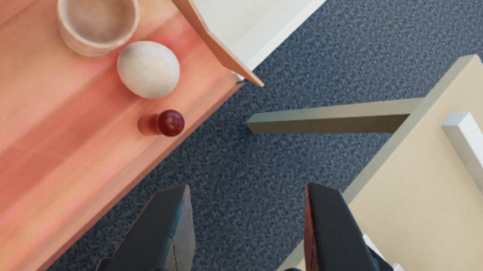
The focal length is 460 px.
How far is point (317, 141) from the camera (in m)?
1.031
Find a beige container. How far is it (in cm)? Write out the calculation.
Position in the image: (94, 31)
Edge pixels: (57, 17), (139, 8)
Size in pixels = sqrt((139 - 57)**2 + (17 - 8)**2) = 82 px
Physical size ~ 4.6 cm
Depth = focal length * physical size / size in pixels = 460 * 4.6 / 82 = 25.8 cm
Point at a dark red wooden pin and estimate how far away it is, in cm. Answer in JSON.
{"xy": [155, 126], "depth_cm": 29.6}
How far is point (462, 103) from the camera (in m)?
0.443
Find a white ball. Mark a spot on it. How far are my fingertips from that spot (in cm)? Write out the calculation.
Where the fingertips would meet: at (245, 222), depth ~ 14.1 cm
White ball: at (149, 69), depth ~ 29.7 cm
Ahead = object depth - fingertip depth = 29.7 - 14.1 = 15.6 cm
Right of the fingertips ~ -7.1 cm
Down from the fingertips ~ -7.4 cm
Distance = sqrt(ahead**2 + right**2 + down**2) = sqrt(15.6**2 + (-7.1)**2 + (-7.4)**2) = 18.7 cm
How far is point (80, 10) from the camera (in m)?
0.282
